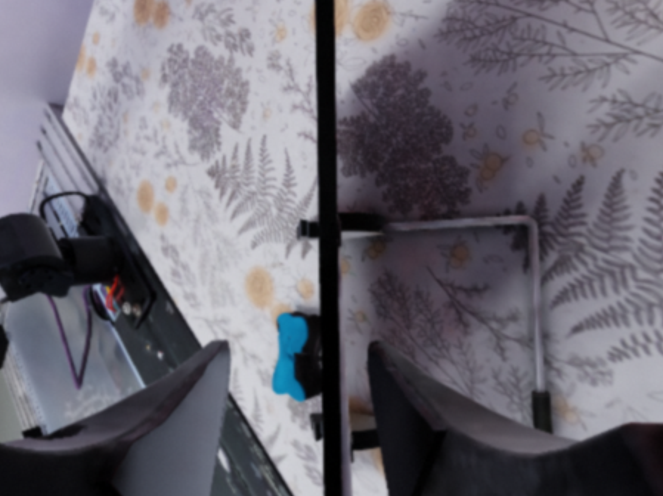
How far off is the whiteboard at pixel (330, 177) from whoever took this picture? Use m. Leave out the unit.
0.131
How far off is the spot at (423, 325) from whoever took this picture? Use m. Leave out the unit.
0.321
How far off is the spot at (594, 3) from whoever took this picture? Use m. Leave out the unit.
0.260
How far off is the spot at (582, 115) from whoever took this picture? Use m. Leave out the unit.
0.264
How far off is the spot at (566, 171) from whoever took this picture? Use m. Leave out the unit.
0.269
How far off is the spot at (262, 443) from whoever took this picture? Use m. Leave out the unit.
0.420
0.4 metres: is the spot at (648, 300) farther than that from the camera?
No.
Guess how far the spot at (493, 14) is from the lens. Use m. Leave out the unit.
0.289
